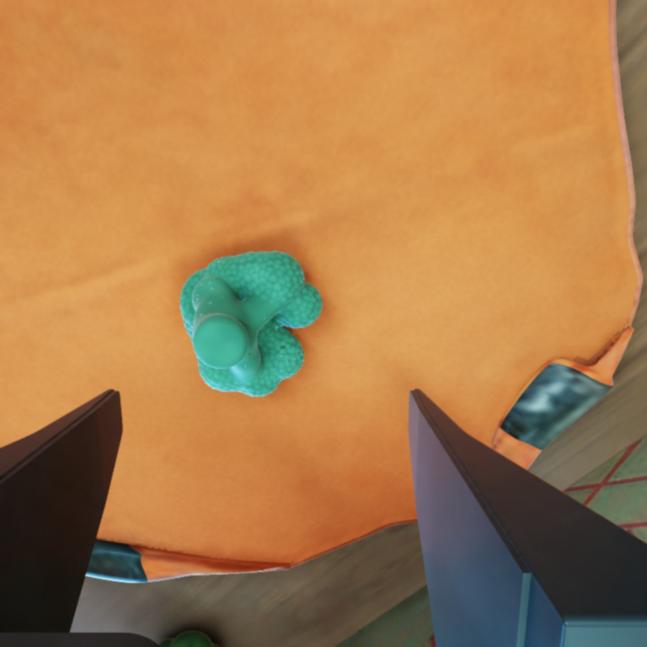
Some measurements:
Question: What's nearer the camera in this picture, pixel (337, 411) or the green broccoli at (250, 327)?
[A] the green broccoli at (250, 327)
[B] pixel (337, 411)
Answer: [A] the green broccoli at (250, 327)

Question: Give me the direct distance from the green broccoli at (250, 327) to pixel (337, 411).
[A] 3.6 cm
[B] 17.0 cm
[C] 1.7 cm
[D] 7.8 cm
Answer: [D] 7.8 cm

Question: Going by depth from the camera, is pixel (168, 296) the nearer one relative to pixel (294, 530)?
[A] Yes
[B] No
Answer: [A] Yes

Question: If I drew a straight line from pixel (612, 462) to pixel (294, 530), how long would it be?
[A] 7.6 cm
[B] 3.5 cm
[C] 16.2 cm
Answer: [C] 16.2 cm

